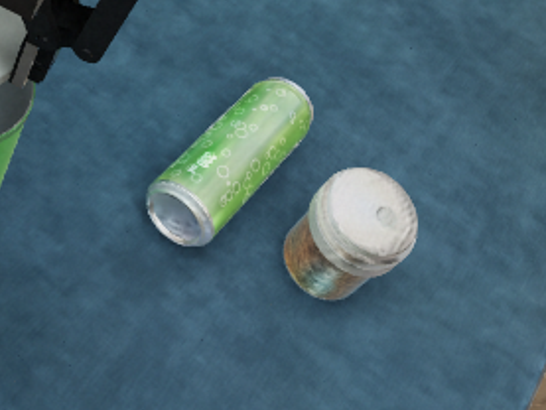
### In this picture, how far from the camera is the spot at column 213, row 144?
0.670 m

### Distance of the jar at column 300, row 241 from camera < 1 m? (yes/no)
Yes

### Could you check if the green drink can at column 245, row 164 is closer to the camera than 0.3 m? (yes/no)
No

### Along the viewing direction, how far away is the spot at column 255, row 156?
0.679 m

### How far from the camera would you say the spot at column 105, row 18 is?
0.365 m

